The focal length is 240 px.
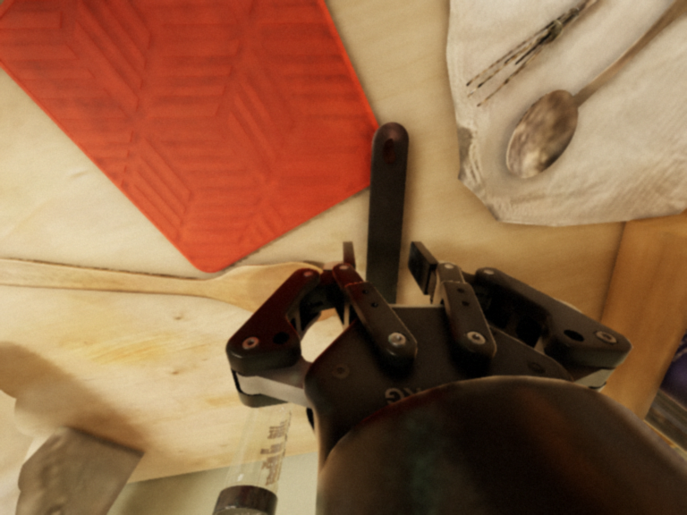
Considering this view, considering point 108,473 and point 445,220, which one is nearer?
point 445,220

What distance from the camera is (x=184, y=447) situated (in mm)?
340

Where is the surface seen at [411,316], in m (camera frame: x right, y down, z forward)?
(0.027, 0.023, 0.094)

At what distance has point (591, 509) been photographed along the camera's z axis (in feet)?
0.09

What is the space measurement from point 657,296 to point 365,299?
0.26 m

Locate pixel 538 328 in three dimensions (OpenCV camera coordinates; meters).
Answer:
(0.090, 0.033, 0.109)

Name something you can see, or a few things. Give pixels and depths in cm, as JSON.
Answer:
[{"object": "glass jar", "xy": [251, 461], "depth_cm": 21.1}, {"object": "wooden spoon", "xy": [241, 281], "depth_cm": 20.6}, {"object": "small metal whisk", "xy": [555, 29], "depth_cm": 13.3}, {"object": "metal spoon", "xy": [530, 133], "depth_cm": 15.7}]

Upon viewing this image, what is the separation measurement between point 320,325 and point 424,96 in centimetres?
20.9

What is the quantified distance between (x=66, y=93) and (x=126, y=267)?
129 millimetres

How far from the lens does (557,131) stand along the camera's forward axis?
6.27 inches

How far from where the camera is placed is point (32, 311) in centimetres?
23.0

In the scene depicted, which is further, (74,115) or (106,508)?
(106,508)

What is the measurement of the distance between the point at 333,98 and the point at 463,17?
84 millimetres

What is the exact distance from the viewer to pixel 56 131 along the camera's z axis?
0.16m

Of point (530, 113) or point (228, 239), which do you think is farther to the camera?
point (228, 239)

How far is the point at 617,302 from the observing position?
217mm

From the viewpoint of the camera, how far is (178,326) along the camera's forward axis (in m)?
0.24

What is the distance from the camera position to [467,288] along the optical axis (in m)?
0.10
